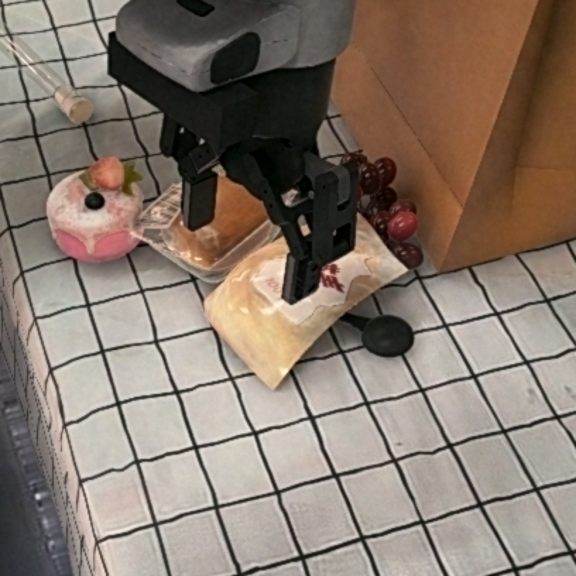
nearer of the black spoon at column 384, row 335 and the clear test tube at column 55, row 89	the black spoon
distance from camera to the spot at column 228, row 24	64 cm
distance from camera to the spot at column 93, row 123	102 cm
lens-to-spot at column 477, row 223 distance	89 cm
